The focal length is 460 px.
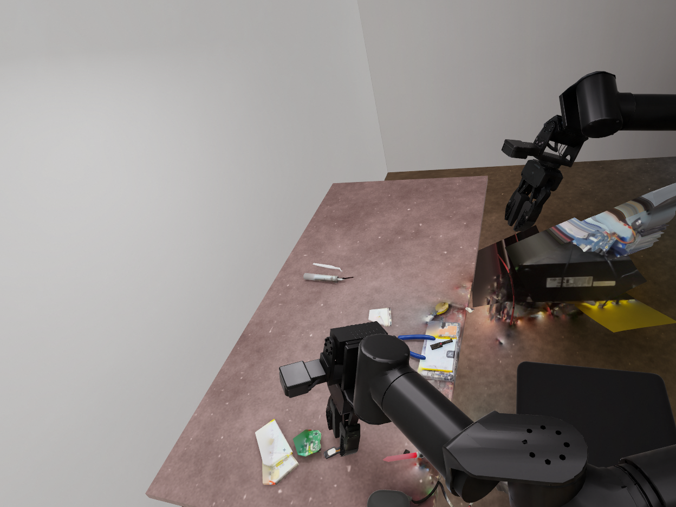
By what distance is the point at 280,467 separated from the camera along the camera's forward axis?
892mm

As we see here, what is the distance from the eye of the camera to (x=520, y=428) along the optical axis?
0.485 meters

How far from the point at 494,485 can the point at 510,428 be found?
107 mm

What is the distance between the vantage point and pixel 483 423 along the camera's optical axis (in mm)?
500

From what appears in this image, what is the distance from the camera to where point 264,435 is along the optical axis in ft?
3.125

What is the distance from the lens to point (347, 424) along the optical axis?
82.7 cm

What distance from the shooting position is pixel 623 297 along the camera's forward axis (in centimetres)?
141.9

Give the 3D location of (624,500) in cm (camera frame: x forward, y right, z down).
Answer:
(44.0, 27.6, 23.7)

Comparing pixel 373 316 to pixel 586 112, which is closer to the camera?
pixel 586 112

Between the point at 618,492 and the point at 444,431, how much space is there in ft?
0.581

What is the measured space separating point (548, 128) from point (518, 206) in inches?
8.05

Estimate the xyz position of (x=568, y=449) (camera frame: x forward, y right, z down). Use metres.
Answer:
(0.454, 0.229, 0.195)

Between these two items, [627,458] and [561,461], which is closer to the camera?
[561,461]

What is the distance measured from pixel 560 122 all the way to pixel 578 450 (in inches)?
31.46

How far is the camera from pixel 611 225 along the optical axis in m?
1.329

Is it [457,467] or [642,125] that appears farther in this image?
[642,125]

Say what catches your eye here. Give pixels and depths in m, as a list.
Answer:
- yellow angular sheet [622,318]: 1.474 m
- open phone [434,362]: 1.011 m
- green circuit board [301,444]: 0.912 m
- white battery [267,439]: 0.943 m

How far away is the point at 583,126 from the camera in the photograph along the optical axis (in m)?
0.962
